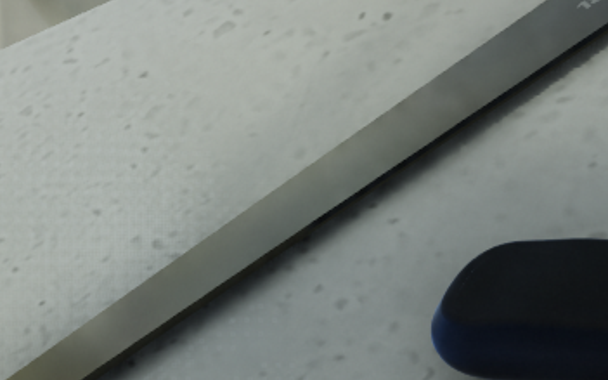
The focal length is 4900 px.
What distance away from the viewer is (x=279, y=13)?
3.334 feet

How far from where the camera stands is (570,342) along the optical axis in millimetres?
861

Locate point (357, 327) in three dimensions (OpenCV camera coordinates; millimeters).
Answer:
(10, 26, 920)

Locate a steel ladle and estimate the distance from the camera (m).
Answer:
[134,321], 0.946 m

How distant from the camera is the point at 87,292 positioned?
96.9 centimetres

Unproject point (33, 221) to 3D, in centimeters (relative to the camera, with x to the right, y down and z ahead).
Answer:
(-5.5, 0.6, 99.7)

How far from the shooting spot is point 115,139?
1007 millimetres

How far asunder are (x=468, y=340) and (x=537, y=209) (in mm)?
54

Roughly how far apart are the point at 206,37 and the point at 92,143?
34mm

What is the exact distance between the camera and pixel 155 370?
36.94 inches

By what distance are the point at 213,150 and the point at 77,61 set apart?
2.38 inches

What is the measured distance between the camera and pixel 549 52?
37.59 inches

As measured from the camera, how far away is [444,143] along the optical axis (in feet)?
3.12

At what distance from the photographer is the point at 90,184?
1.00m

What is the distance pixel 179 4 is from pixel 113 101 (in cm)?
3.0
